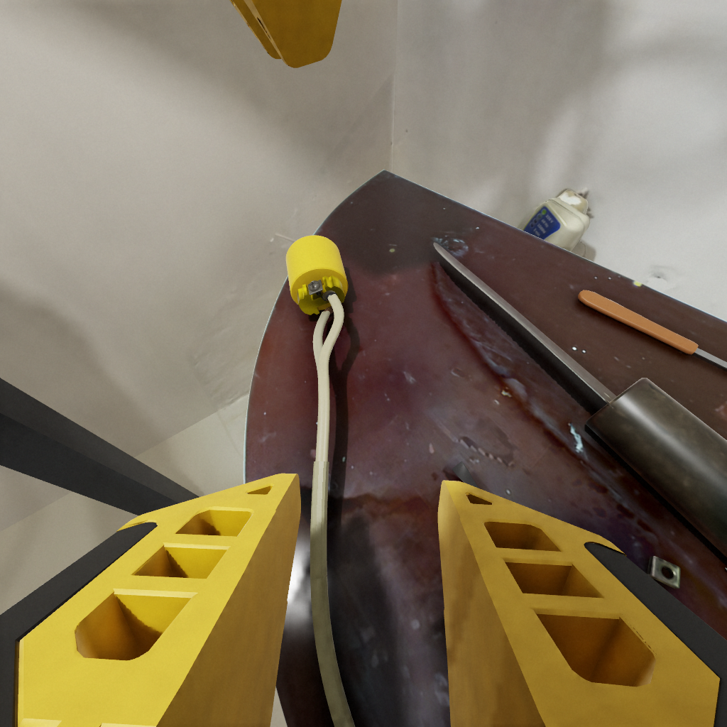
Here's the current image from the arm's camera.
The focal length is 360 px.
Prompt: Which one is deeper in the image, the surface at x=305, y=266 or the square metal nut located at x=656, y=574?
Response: The surface at x=305, y=266

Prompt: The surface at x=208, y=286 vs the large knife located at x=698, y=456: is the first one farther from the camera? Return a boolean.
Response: True

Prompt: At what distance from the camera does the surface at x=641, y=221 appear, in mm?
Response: 372 mm

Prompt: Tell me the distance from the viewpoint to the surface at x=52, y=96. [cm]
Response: 34.7 cm

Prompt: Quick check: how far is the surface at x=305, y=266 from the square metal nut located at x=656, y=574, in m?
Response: 0.192 m

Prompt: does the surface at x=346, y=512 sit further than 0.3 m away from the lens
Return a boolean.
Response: False

